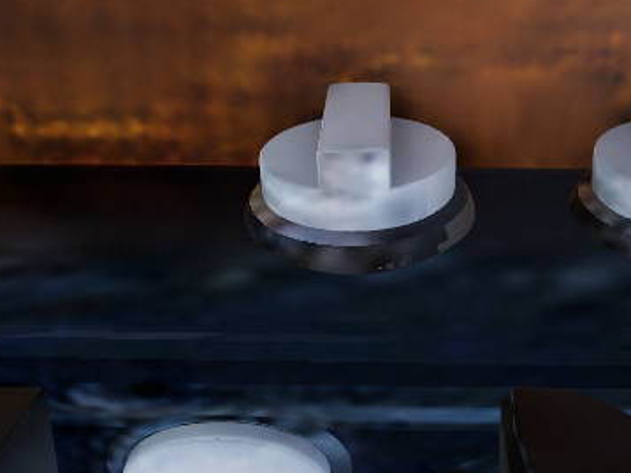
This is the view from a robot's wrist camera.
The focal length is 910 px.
The distance of the point at (217,357) from the stove knob located at (340,167) is about 30 mm.
As for the point at (566,174) and the stove knob located at (340,167), the farther away is the point at (566,174).
The depth at the point at (394,331) is 118 mm.
By my estimate, the point at (459,62) is 142 mm from the camera.
